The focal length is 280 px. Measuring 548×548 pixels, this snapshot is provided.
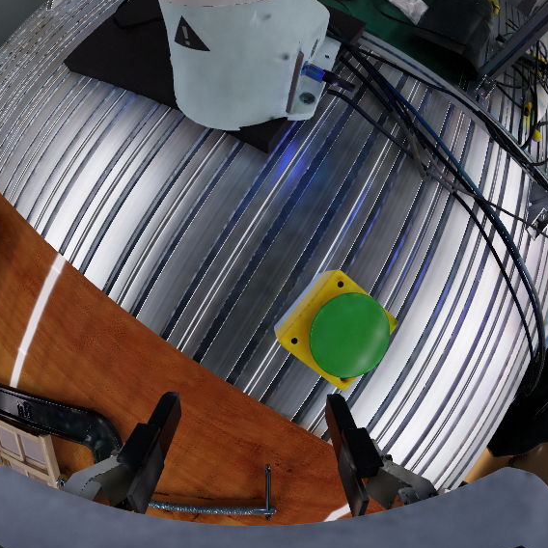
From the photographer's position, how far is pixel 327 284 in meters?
0.206

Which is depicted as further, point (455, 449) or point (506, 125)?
point (506, 125)

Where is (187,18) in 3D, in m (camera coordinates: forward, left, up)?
(0.129, 0.056, 0.172)

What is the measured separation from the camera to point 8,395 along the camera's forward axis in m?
0.230

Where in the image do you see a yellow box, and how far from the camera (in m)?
[342,331], 0.182 m

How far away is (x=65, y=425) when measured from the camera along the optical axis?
23.3 cm

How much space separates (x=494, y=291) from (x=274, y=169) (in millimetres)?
320

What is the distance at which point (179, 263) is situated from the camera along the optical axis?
0.266 m

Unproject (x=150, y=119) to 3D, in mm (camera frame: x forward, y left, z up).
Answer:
(272, 141, 180)

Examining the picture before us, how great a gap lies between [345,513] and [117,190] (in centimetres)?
47.4

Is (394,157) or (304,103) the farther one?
(394,157)

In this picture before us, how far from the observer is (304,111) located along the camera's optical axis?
0.252 metres

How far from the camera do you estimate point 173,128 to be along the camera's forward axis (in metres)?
0.283

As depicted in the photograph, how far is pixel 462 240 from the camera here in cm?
29.7

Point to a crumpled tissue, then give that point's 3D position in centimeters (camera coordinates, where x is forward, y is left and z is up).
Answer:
[415,8], at (33.3, -28.7, 52.7)

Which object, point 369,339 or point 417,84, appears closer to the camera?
point 369,339

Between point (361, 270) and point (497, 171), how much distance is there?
0.274 metres

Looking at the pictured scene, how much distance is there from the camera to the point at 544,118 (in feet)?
1.220

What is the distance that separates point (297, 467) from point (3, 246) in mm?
459
